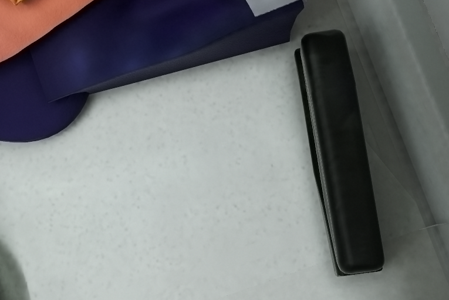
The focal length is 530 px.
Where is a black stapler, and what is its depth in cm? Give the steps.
Position in the image: (324, 88)
Edges: (318, 31), (359, 274)
Apparent size = √((359 - 318)² + (274 - 31)²) = 246 px
Actual size ≈ 14.8 cm
Distance from the camera = focal length × actual size / apparent size = 530 × 14.8 / 246 = 31.9 cm
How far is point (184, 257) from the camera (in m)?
0.366
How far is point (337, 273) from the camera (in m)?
0.343
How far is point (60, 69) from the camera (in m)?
0.362
